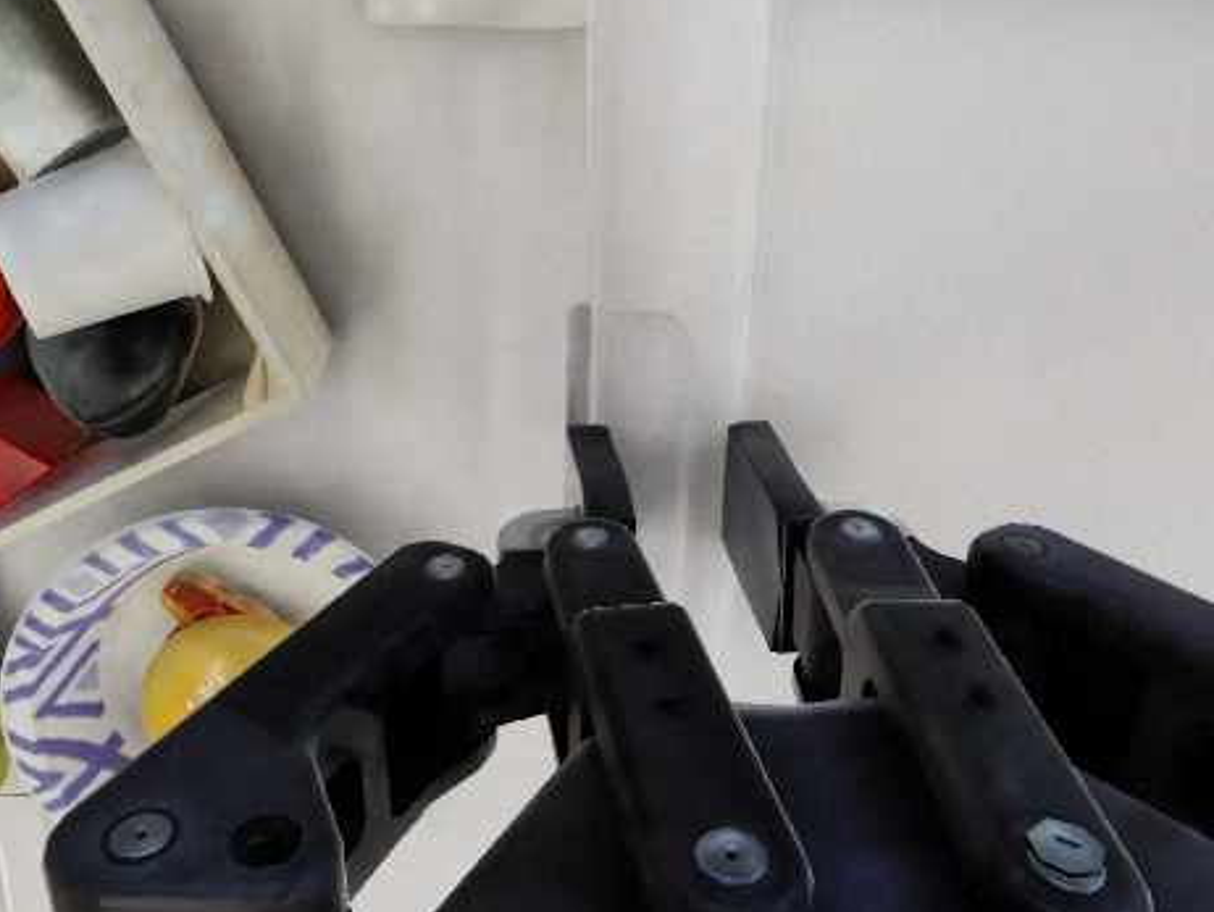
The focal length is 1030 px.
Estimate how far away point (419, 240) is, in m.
0.333
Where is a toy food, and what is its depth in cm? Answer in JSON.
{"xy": [206, 597], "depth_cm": 35.3}
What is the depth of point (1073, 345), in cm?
18.0
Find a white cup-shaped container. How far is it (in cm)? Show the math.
Location: (61, 269)
Opposite edges: (13, 292), (183, 208)
Apparent size = √((183 − 13)² + (292 − 208)²) = 190 px
Real size ≈ 4.6 cm
Depth = focal length × real size ÷ apparent size = 1030 × 4.6 ÷ 190 = 24.9 cm
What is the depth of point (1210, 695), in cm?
10.7
